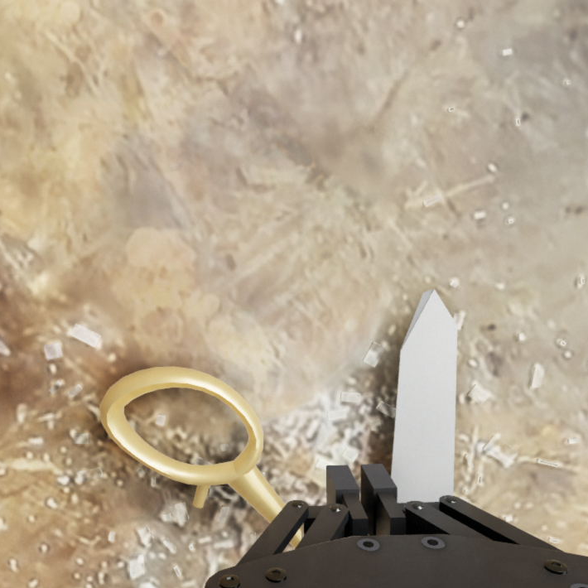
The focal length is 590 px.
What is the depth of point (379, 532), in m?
0.171
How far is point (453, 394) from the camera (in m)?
0.197
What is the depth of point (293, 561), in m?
0.134
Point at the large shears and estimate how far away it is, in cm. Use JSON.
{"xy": [430, 407], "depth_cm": 19.8}
